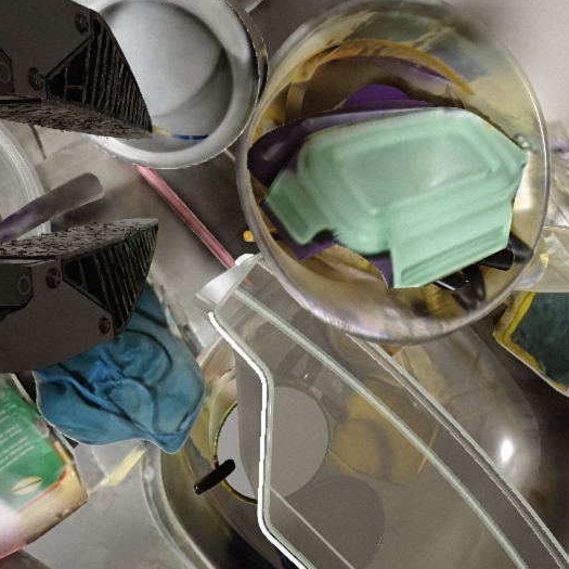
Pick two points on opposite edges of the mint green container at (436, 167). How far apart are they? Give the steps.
Physical size ≈ 10.5 cm
Opposite edges: (373, 264), (412, 110)
Size in the image = √((412 − 373)² + (264 − 110)²) = 159 px
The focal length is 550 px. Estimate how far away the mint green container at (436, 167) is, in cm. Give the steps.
Distance from the camera = focal length × physical size / size in the image = 550 × 10.5 / 159 = 36.3 cm
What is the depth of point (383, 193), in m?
0.363
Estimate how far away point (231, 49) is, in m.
0.287
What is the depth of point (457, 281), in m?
0.426
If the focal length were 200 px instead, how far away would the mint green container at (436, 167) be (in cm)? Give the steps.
Distance from the camera = focal length × physical size / size in the image = 200 × 10.5 / 159 = 13.2 cm
